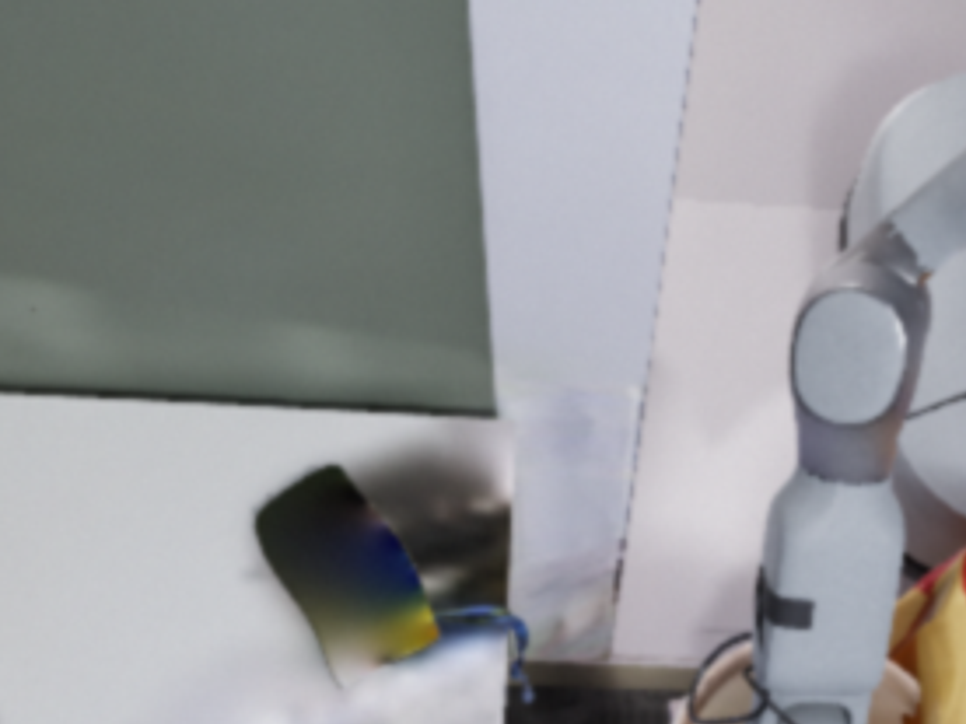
- the dark rounded slab seen at [358, 627] grip opening (m): 0.1
